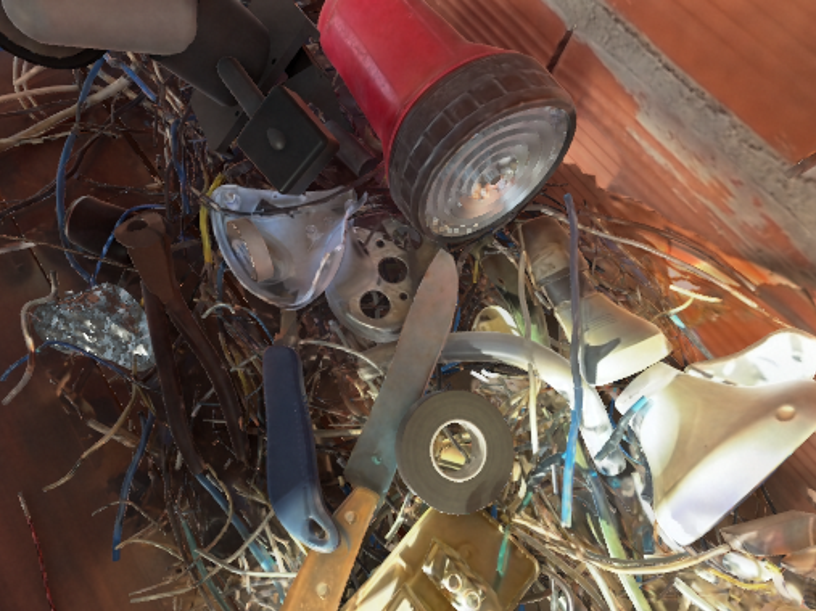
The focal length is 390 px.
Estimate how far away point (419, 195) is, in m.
0.237
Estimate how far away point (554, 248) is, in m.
0.284
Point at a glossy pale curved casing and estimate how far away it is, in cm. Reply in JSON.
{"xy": [686, 431], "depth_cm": 24.0}
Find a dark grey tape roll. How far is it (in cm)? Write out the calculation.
Position in the image: (467, 492)
Opposite edges: (412, 406), (500, 495)
Size in pixels = √((500 − 412)² + (495 − 406)²) = 125 px
Actual size ≈ 7.4 cm
Distance from the camera = focal length × actual size ÷ size in pixels = 390 × 7.4 ÷ 125 = 23.1 cm
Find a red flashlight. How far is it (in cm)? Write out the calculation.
Position in the image: (456, 180)
Opposite edges: (375, 130), (532, 57)
Size in pixels = √((532 − 375)² + (130 − 57)²) = 173 px
Actual size ≈ 10.6 cm
Distance from the camera = focal length × actual size ÷ size in pixels = 390 × 10.6 ÷ 173 = 23.9 cm
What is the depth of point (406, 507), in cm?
24.7
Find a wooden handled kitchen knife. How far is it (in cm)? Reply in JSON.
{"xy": [427, 320], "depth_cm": 27.2}
